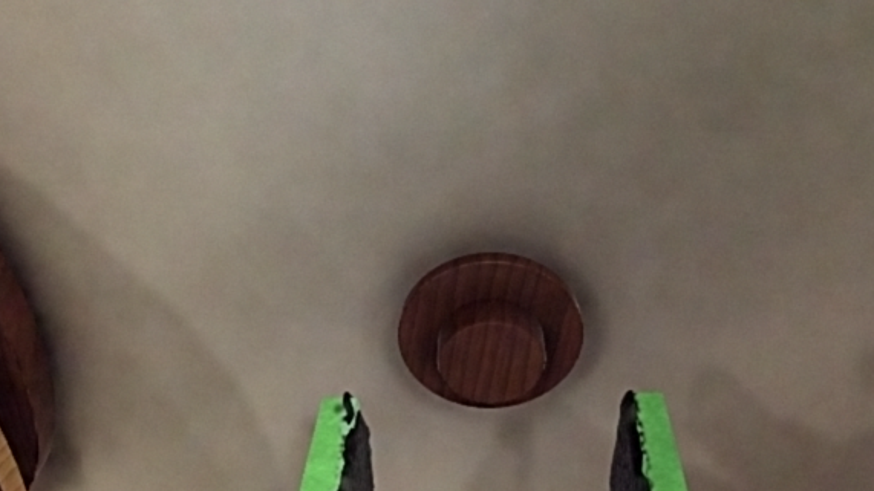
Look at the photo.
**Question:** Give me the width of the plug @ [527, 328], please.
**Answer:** around 1.5 inches

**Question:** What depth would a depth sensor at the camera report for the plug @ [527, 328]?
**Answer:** around 5.5 inches

